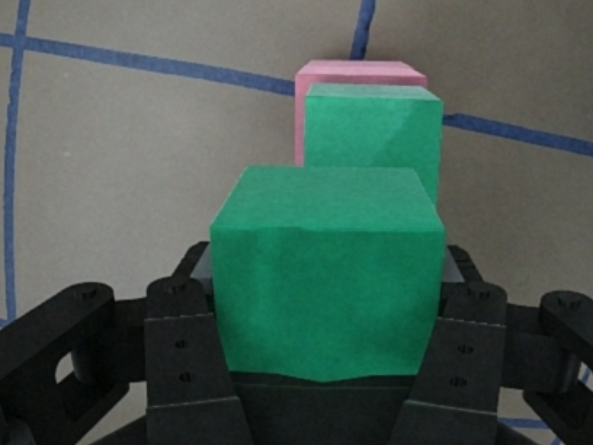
Operator: The point at (150, 19) is how far from the camera in centimetres? Reply in plain English.
Robot: I'd estimate 33.9 cm.
Operator: What distance is the point at (372, 105) from the camera at in centimetres? Reply in plain English.
Robot: Depth: 18.2 cm.
Operator: Given the point at (436, 172) and the point at (566, 359), return the one farther from the camera. Reply in plain English.
Robot: The farther one is the point at (436, 172).
Operator: Depth reading at the point at (532, 23) in centimetres? Reply in plain English.
Robot: The camera is 32.1 cm from the point at (532, 23).
Operator: What is the depth value of the point at (115, 0) in centimetres? Reply in plain English.
Robot: Its depth is about 33.7 cm.
Operator: Camera distance of the point at (198, 15) in centimetres? Reply in plain English.
Robot: I'd estimate 33.6 cm.
